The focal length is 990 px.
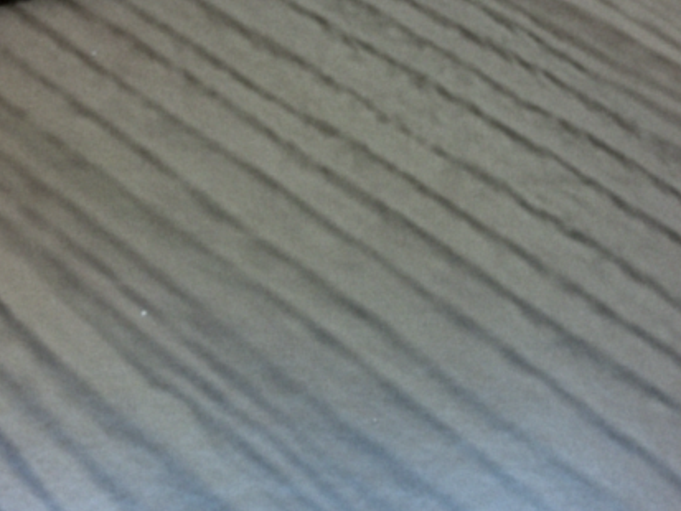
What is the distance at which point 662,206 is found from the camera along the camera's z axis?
185mm

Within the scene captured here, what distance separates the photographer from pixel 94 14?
0.630 feet

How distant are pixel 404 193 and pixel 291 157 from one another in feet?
0.07

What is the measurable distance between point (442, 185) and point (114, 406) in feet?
0.23

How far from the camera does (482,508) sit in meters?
0.15

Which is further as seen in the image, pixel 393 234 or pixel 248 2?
pixel 248 2

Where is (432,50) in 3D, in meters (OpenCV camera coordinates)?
(0.018, -0.041, 0.196)

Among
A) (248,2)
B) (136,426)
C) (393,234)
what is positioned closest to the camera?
(136,426)

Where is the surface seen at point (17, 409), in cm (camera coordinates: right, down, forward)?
(-5.0, 2.4, 15.5)

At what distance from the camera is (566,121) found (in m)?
0.19

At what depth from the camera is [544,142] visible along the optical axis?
0.619ft

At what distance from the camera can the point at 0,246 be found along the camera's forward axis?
6.57 inches

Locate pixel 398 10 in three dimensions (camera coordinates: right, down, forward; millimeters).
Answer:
(12, -50, 200)

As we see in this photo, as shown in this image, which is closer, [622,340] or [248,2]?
[622,340]

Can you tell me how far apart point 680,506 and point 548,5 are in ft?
0.34

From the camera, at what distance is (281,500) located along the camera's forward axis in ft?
0.50

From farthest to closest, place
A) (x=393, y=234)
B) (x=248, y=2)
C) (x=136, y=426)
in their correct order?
(x=248, y=2) → (x=393, y=234) → (x=136, y=426)

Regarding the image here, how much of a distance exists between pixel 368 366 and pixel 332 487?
0.068 ft

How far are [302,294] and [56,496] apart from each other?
0.05m

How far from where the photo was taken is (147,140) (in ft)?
0.59

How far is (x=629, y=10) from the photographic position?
0.21 meters

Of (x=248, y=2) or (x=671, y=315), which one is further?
(x=248, y=2)

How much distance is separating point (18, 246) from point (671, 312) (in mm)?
114
